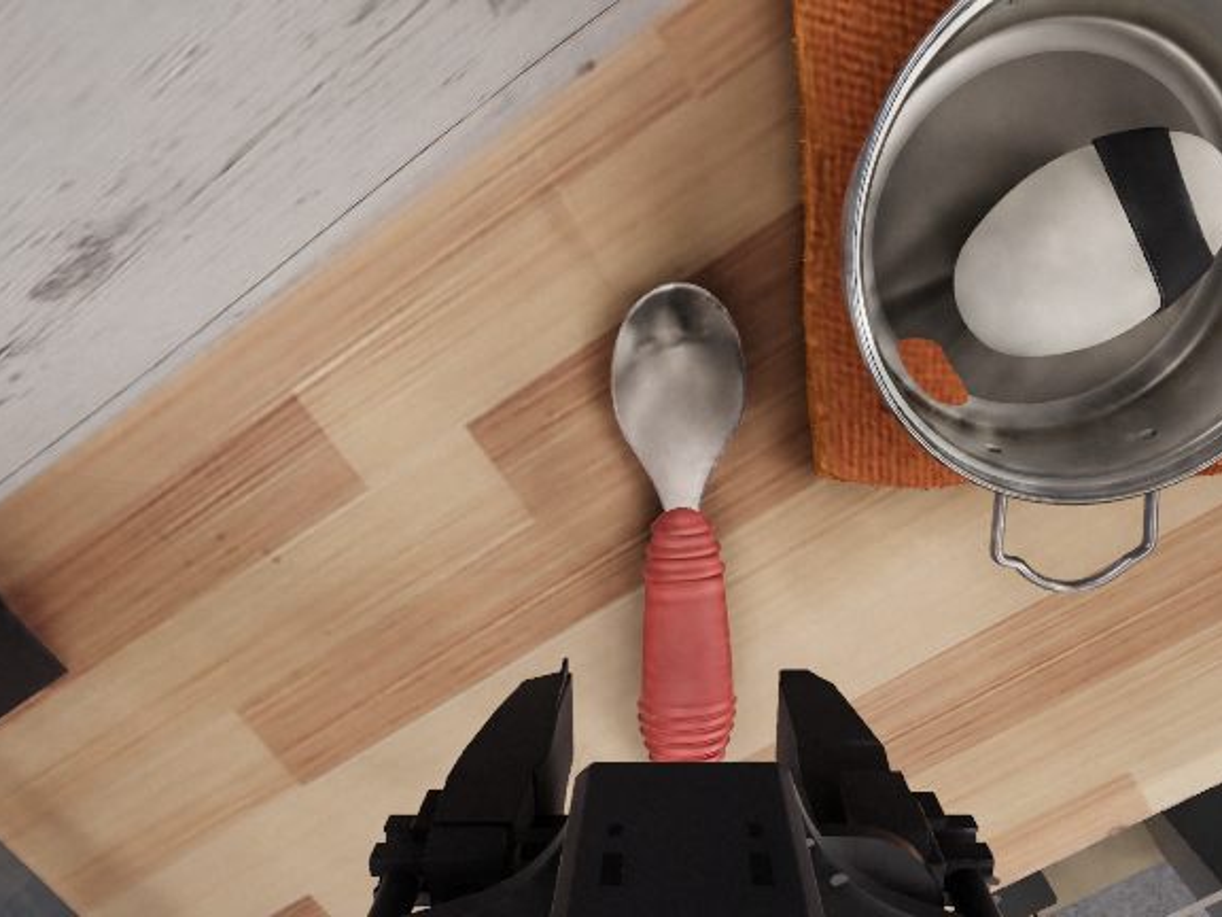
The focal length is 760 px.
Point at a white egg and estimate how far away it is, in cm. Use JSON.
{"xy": [1093, 213], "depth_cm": 13.1}
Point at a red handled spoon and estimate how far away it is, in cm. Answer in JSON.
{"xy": [684, 663], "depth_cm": 18.7}
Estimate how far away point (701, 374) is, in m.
0.184
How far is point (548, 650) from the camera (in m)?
0.207
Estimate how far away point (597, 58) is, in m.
0.168
